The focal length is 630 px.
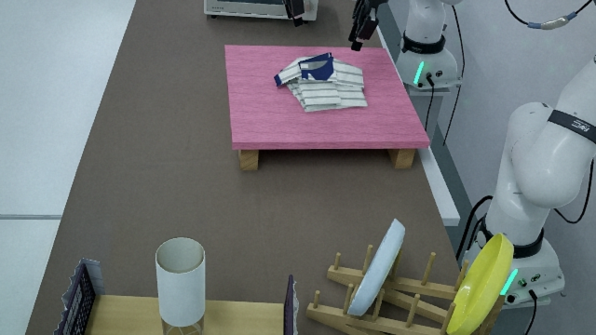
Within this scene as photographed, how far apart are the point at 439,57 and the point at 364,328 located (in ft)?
3.639

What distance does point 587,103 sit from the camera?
1.066 meters

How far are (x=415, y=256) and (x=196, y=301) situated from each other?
22.97 inches

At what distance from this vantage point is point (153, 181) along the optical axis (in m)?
1.386

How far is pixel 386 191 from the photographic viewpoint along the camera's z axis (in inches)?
56.45

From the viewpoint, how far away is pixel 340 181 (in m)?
1.444

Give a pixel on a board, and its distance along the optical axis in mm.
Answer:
(250,87), 1545 mm

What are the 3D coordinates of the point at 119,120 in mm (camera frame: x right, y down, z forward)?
(-438, -116, 1547)

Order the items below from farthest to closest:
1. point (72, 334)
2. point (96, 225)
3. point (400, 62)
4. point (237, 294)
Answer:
1. point (400, 62)
2. point (96, 225)
3. point (237, 294)
4. point (72, 334)

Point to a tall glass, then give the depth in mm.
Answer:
[185,260], 856 mm

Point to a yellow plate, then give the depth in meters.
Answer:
(479, 288), 1.068 meters

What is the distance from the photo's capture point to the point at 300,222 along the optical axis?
4.356ft

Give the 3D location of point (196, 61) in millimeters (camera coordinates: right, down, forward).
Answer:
(-290, -303, 1803)

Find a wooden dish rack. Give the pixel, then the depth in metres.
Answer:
[372,325], 1.077 metres

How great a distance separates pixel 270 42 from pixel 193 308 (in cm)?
123.9

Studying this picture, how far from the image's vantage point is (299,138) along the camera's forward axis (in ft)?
4.588

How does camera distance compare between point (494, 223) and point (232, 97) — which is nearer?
point (494, 223)

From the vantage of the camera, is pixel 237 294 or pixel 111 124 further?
pixel 111 124

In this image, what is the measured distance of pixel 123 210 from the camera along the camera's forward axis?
4.291ft

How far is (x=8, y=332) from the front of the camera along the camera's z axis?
1060 mm

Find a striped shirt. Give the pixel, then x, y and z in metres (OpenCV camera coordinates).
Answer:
(341,78), at (0.106, -0.217, 1.538)

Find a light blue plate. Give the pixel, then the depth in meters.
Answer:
[376, 274], 0.994 meters

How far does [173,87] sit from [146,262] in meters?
0.630
